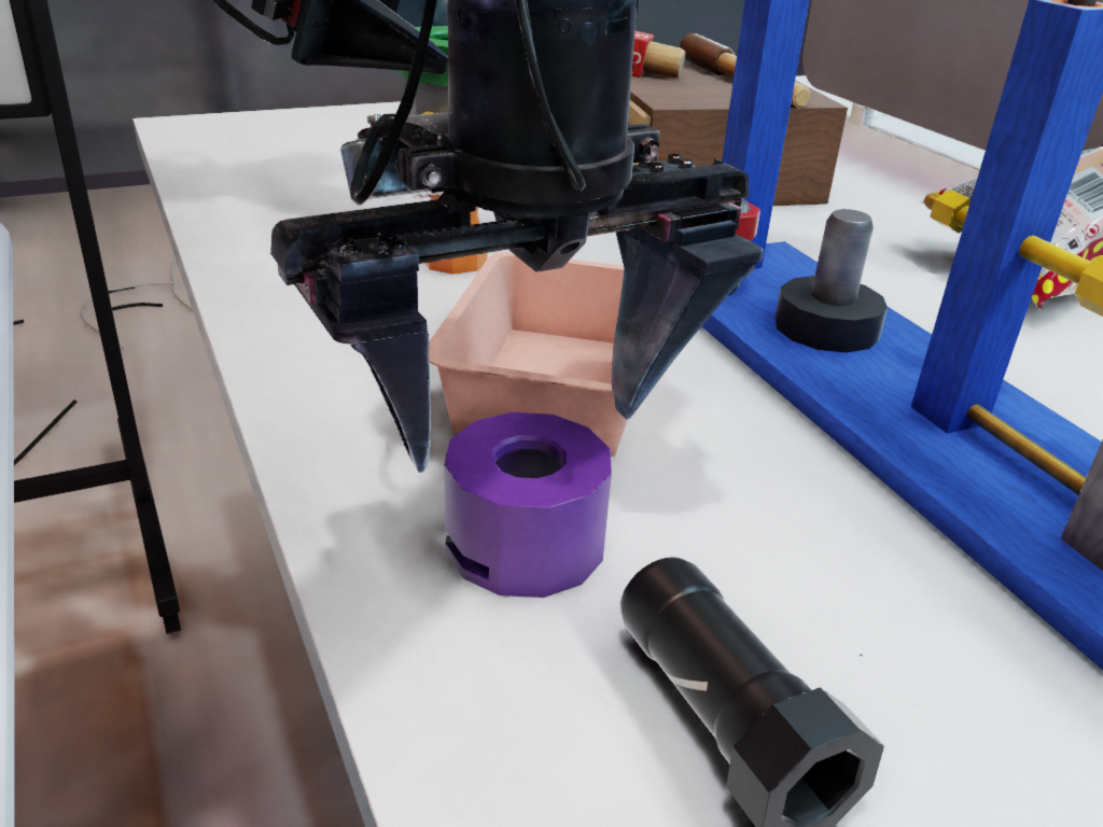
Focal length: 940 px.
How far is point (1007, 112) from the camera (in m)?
0.392
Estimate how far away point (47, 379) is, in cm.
191.2
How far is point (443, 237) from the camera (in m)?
0.287
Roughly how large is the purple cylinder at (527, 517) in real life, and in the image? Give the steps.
Real size ≈ 7.6 cm
Edge pixels: (527, 413), (527, 596)
Size in pixels = 596 − 413 = 183 px
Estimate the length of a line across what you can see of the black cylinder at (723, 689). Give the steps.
Real size ≈ 9.8 cm
Edge pixels: (624, 590), (847, 812)
Size in pixels = √((847 − 624)² + (812 − 590)²) = 315 px
